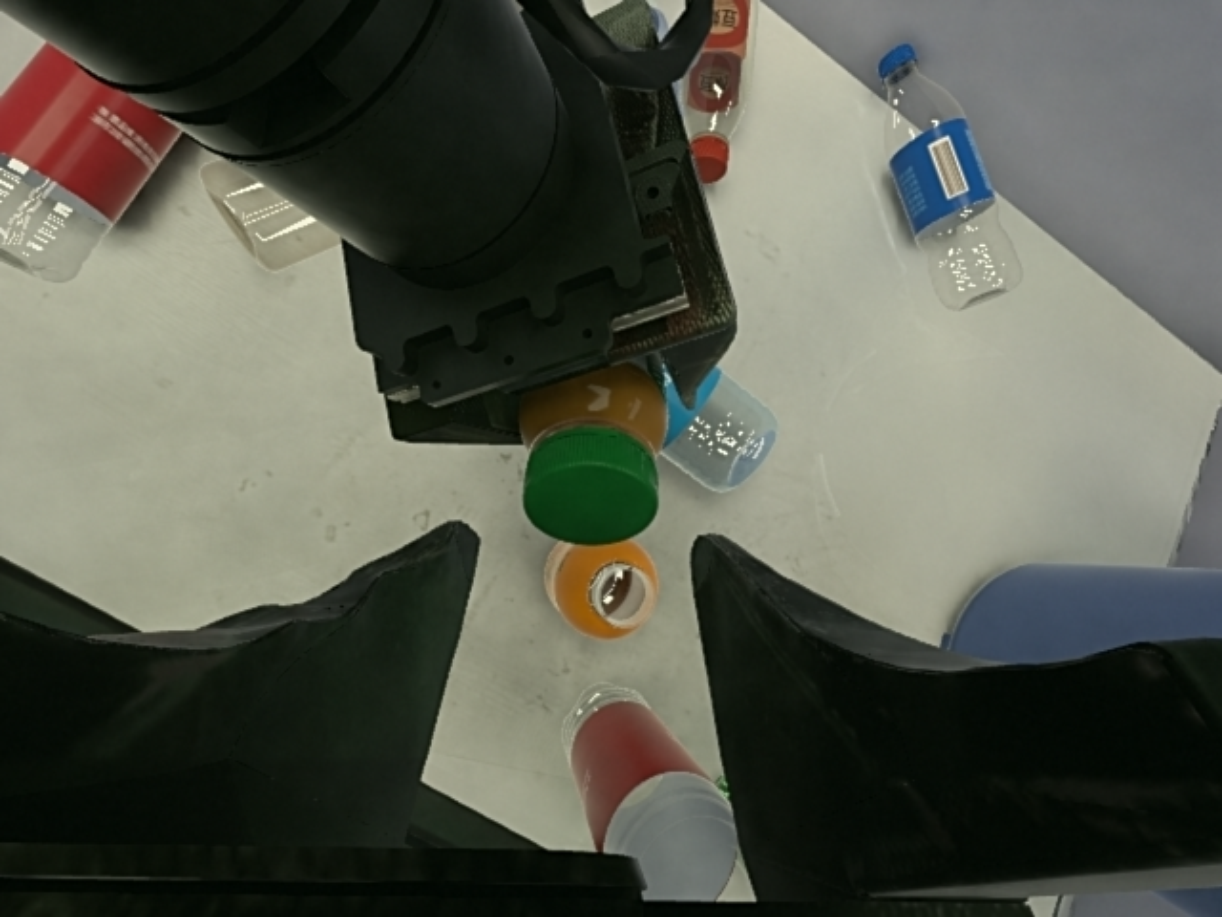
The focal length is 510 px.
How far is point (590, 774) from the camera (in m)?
0.271
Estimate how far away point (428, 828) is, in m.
0.351
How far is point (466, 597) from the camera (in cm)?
13.6
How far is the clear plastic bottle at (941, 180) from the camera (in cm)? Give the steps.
Real size ≈ 22.4 cm
Endpoints: (898, 65), (986, 301)
Apparent size = sqrt((986 - 898)^2 + (301 - 65)^2) = 252 px
Distance = focal length * real size / apparent size = 510 * 22.4 / 252 = 45.3 cm
